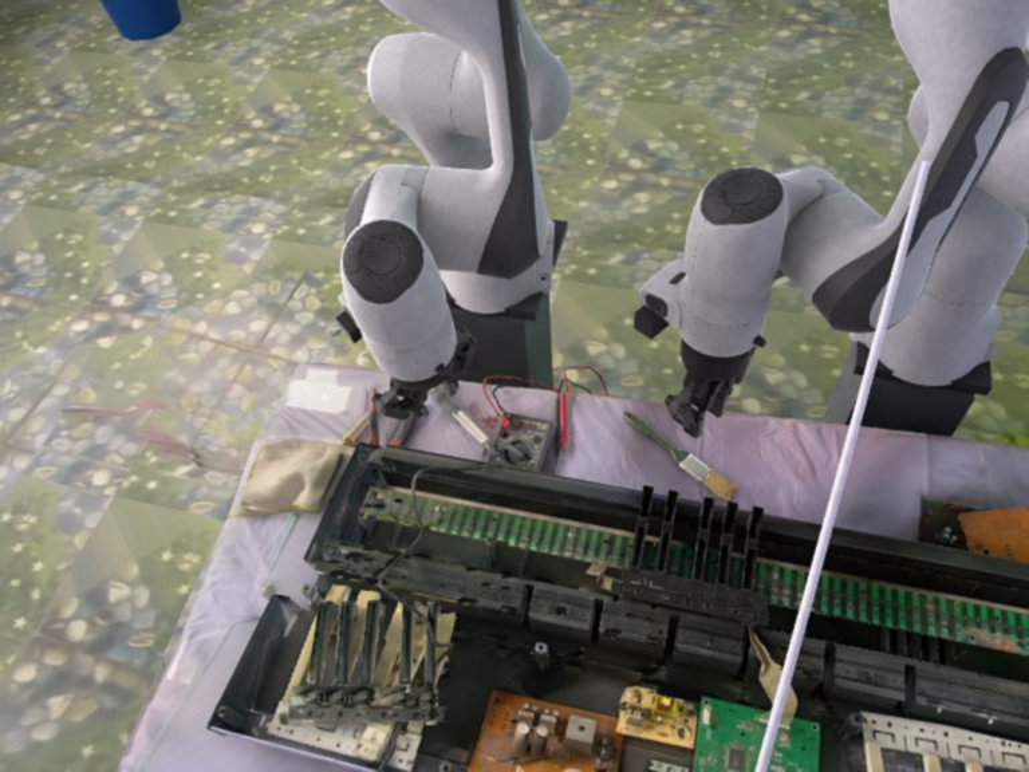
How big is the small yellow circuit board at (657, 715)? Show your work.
Physical span ≈ 8.1 cm
Endpoints: (619, 707), (696, 724)
Apparent span = √((696 - 619)² + (724 - 707)²) = 79 px
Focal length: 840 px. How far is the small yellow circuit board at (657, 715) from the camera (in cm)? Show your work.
Distance from the camera = focal length × physical span / apparent span = 840 × 8.1 / 79 = 86.1 cm
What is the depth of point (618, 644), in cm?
92.8
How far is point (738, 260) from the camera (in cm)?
74.8
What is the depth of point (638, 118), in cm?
249.6
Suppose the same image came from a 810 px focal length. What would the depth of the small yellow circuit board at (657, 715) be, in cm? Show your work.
Distance from the camera = focal length × physical span / apparent span = 810 × 8.1 / 79 = 83.1 cm
